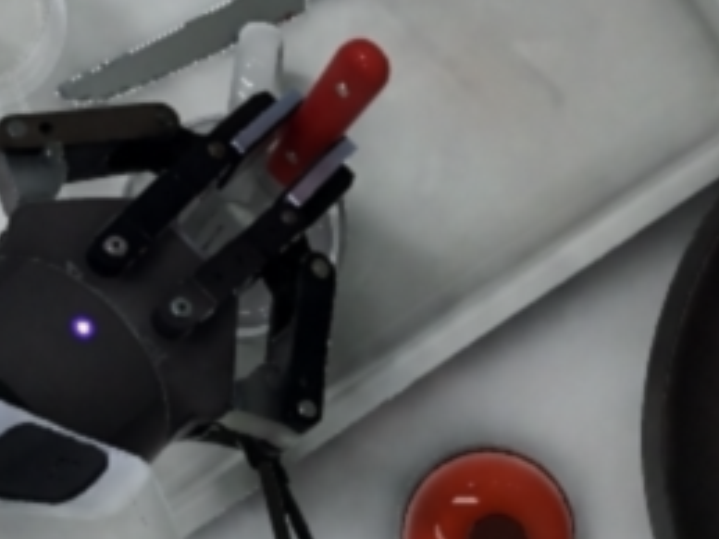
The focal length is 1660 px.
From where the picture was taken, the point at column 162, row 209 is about 48.7 cm away.
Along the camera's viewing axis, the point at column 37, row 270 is 44.0 cm out.
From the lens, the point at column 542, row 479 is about 64.8 cm away.
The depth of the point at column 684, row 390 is 66.2 cm.
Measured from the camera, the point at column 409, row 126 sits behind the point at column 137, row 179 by 9.3 cm.
